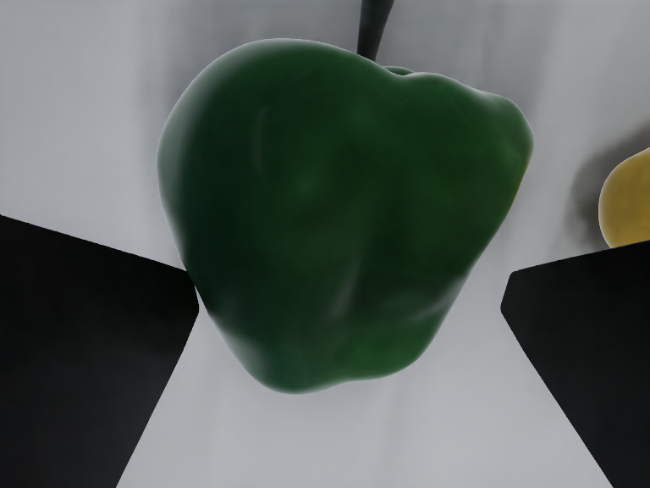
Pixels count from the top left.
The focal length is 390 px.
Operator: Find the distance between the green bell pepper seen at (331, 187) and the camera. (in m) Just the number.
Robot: 0.061
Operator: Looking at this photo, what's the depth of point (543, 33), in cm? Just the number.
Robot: 13.6
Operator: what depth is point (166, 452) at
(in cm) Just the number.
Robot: 15.6
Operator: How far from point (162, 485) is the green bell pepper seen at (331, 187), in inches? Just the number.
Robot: 6.4
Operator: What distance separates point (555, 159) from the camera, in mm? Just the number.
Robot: 149
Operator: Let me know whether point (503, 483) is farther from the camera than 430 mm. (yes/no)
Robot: no
